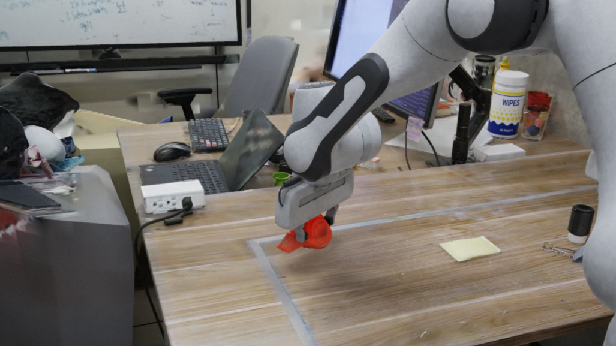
the white wipes canister seen at (502, 111) how wide Answer: Approx. 10 cm.
Between the black keyboard seen at (202, 129) and the white power strip seen at (156, 193), which is at greater depth? Answer: The black keyboard.
The white wipes canister seen at (502, 111), length end to end? Answer: Approx. 23 cm.
